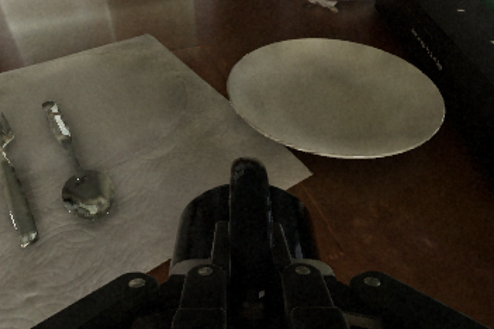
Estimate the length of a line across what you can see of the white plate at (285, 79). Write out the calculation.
Real span ≈ 21.6 cm
Edges: (228, 80), (444, 116)
Apparent span = √((444 - 228)² + (116 - 80)²) = 219 px
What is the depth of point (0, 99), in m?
0.419
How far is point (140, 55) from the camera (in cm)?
49.9
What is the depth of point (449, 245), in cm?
27.5
